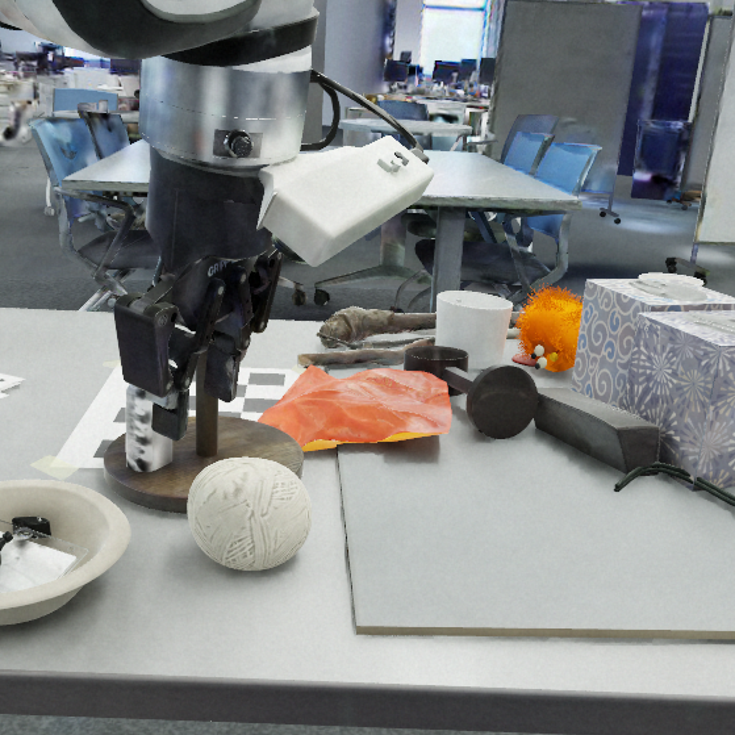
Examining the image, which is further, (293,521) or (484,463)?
(484,463)

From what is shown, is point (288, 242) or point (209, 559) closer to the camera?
point (288, 242)

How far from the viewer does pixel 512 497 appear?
72.3 centimetres

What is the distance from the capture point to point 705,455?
29.42 inches

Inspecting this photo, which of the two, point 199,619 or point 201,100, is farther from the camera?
point 199,619

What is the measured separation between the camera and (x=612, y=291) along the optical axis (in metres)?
0.886

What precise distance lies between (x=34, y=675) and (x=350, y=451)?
0.361m

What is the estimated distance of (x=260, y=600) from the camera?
57.1 centimetres

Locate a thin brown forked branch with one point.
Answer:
[393,356]

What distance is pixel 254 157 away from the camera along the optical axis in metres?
0.437

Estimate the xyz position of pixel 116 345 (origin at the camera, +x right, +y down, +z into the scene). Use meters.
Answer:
(-0.309, -0.028, 1.056)

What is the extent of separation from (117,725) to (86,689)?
43.17 inches

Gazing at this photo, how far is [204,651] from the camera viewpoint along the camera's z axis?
20.34 inches

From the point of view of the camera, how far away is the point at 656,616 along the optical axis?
57.3 centimetres

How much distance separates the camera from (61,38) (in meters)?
0.349

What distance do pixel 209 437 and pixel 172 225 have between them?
0.998 feet

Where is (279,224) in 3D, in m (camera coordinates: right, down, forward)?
(-0.041, -0.067, 0.406)

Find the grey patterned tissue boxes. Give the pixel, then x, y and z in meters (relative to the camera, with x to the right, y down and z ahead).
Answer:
(725, 381), at (0.294, 0.012, 0.730)

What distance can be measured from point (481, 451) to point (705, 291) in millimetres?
300
